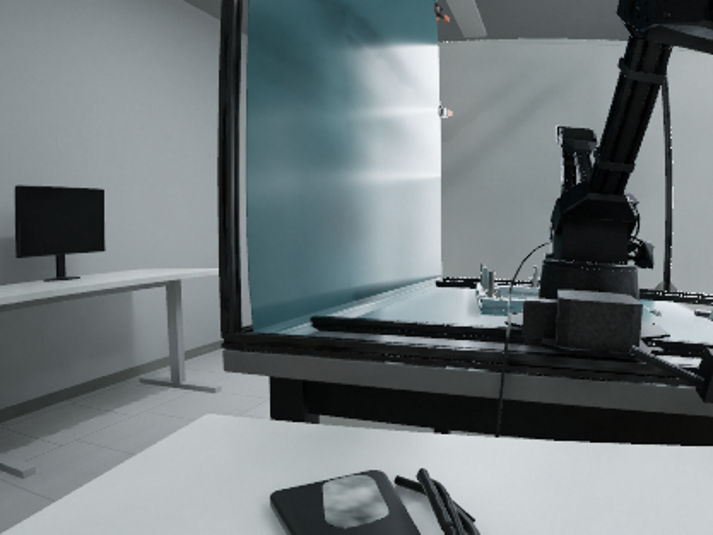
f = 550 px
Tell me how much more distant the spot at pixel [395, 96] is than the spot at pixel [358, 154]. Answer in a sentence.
It's 24 cm farther away.
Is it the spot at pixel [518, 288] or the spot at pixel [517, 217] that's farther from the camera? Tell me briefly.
Farther: the spot at pixel [517, 217]
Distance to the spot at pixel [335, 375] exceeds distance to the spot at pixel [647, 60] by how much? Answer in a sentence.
The spot at pixel [335, 375] sits 15 cm further back.
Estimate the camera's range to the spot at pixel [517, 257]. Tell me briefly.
Roughly 193 cm.
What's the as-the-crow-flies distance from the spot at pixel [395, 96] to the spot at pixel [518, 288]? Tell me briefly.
Just about 54 cm.
